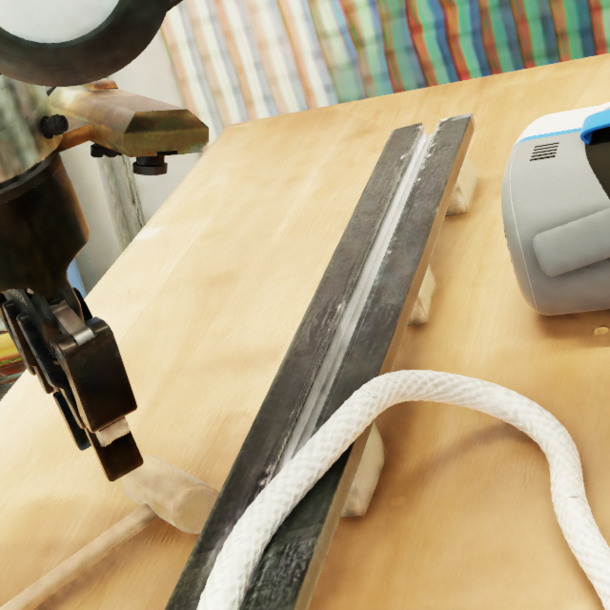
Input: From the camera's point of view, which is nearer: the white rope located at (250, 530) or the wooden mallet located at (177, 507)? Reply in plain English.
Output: The white rope, by the look of it.
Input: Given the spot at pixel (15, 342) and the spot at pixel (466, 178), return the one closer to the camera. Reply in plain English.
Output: Should be the spot at pixel (15, 342).
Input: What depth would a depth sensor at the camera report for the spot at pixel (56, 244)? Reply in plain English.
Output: 0.670 m from the camera.
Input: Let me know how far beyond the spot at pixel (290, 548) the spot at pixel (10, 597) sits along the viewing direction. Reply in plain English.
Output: About 0.136 m.
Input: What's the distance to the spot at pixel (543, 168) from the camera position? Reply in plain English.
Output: 0.840 m, roughly.
